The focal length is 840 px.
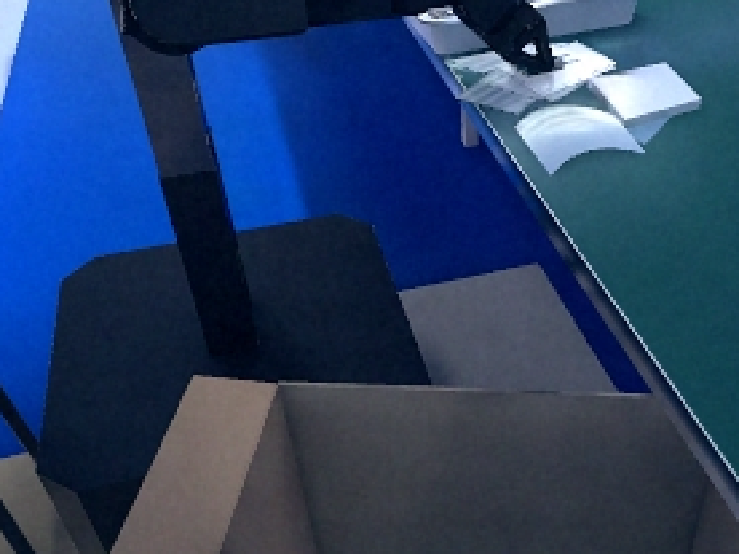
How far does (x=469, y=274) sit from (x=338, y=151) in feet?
2.384

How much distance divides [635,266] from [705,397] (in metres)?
0.171

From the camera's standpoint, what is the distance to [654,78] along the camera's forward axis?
102.4 centimetres

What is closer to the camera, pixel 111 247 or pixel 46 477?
pixel 46 477

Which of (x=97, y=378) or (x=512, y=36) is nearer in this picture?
(x=512, y=36)

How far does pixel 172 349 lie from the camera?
1488mm

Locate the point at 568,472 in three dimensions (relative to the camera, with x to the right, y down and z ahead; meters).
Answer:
(0.288, 0.282, 1.175)

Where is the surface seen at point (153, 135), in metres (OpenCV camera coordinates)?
(-0.295, -0.197, 1.211)

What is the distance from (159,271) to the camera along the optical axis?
1.674m

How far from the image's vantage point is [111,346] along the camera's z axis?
1510 mm

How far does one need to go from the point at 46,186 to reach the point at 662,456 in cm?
196.5

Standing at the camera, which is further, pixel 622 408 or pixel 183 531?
pixel 622 408

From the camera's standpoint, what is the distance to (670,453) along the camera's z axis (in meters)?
1.119

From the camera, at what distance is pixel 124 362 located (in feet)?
4.833

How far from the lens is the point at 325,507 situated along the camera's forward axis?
1310mm

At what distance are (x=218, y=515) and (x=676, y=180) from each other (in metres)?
0.639

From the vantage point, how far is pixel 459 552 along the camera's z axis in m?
1.334
